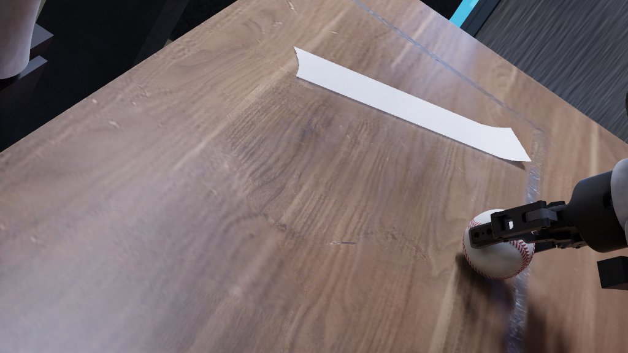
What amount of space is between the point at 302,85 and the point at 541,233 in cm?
35.8

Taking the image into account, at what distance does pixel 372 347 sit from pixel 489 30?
2.183 m

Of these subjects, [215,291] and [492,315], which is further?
[492,315]

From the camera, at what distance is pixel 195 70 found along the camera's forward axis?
1.065 m

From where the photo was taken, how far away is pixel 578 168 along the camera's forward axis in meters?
1.487

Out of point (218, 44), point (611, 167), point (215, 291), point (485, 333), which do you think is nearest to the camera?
point (215, 291)

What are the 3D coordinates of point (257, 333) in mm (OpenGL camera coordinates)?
(-45, -123, -775)

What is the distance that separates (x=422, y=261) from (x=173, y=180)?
28.1 cm

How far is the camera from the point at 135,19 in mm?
1281

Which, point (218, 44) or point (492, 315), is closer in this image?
point (492, 315)

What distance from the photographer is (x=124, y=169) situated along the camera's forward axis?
2.791 ft

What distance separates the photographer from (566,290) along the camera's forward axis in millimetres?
1136

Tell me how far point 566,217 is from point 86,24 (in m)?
0.692

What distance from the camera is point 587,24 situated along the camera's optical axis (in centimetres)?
281.8

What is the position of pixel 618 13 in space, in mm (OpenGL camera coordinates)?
(860, 462, -2784)

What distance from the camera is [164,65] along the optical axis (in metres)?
1.037

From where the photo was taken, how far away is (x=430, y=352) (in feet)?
2.905
